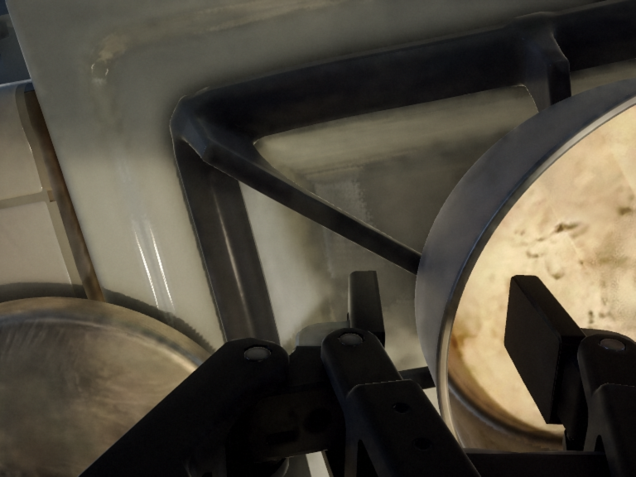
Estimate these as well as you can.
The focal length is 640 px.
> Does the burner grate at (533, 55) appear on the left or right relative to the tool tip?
Right.
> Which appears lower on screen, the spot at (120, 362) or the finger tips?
The spot at (120, 362).
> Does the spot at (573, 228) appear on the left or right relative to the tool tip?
Right.
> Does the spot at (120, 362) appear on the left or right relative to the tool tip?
Left.
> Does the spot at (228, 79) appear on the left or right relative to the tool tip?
Left.
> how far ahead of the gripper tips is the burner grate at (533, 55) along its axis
6.5 cm.
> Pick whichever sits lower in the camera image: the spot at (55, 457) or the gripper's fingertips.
The spot at (55, 457).
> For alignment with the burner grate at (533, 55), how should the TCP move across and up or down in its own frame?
3.8 cm right, 6.1 cm up.
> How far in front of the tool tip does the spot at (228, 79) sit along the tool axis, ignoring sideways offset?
7.6 cm.
